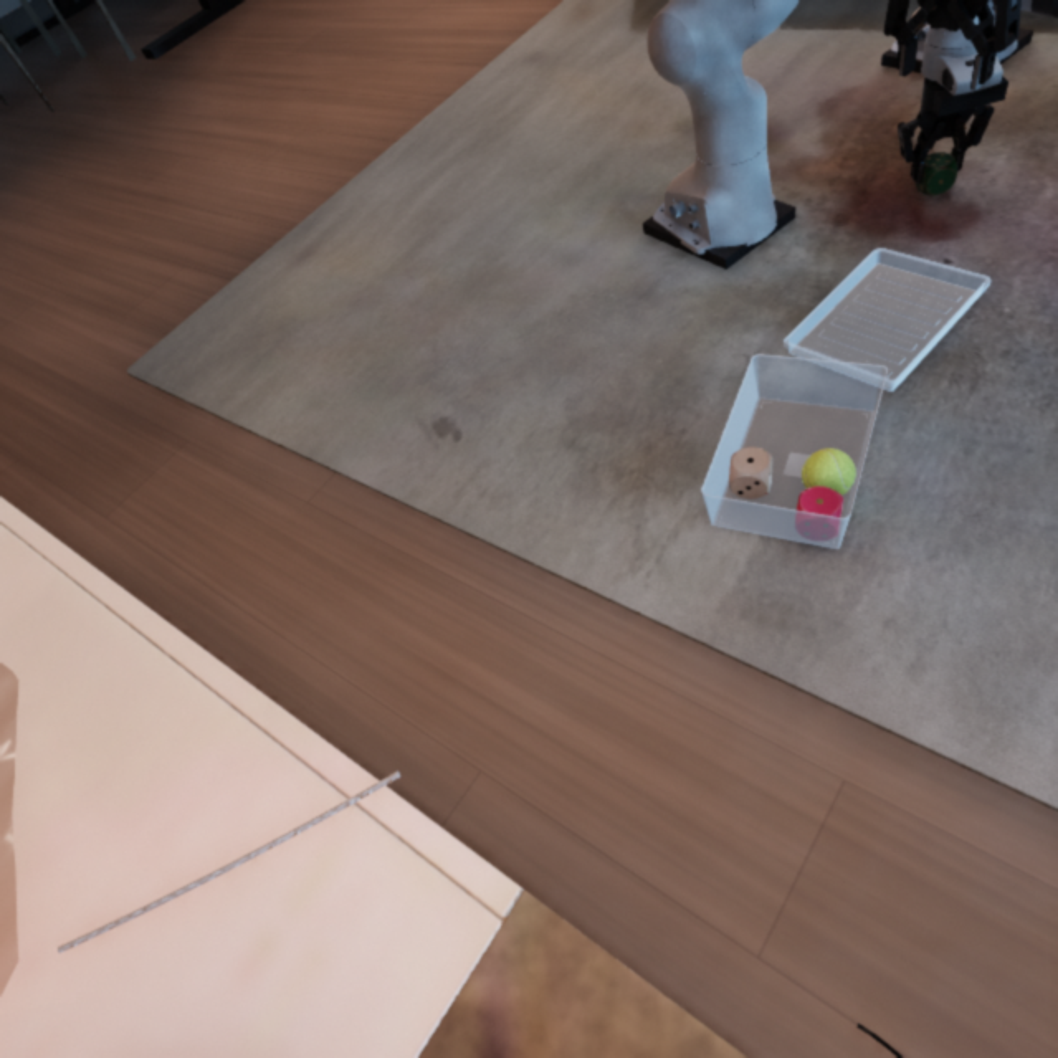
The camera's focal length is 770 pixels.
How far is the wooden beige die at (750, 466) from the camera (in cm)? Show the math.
Physical size ~ 6.8 cm
Endpoints: (750, 446), (750, 498)
Size in pixels = 498 - 446 = 52 px
Distance from the camera = focal length * physical size / size in pixels = 770 * 6.8 / 52 = 100.7 cm
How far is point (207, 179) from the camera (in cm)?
209.3
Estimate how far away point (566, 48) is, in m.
2.007
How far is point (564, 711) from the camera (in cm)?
90.6
